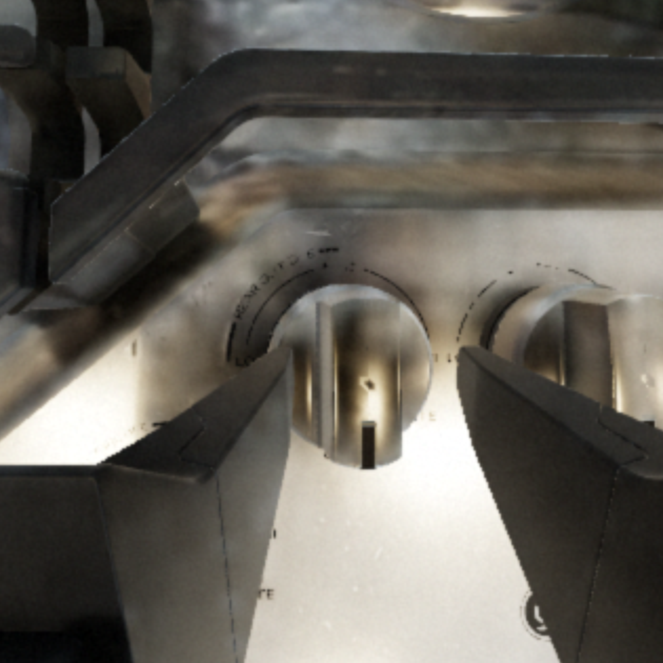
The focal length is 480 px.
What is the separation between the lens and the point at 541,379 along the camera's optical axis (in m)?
0.09

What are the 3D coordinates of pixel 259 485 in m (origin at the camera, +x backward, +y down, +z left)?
(-0.079, 0.023, 0.011)

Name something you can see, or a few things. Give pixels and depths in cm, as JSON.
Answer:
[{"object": "hob grate", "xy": [466, 85], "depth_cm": 11.3}]

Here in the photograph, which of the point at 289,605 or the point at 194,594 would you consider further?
the point at 289,605

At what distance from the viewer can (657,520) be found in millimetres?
53

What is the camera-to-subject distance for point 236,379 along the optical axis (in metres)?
0.09

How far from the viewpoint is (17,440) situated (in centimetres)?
13.8

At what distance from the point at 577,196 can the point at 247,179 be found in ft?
0.35

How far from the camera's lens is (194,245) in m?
0.14

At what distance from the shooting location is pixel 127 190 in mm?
106

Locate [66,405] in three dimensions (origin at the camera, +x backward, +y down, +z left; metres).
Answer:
(-0.138, 0.020, 0.075)

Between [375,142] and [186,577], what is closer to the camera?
[186,577]

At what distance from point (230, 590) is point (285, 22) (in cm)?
18.5

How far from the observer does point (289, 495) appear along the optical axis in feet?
0.48

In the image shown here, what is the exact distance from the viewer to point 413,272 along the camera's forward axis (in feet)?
0.47

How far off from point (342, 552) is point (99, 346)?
9.2 centimetres

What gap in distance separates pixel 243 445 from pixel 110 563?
31 mm

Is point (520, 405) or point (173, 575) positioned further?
point (520, 405)
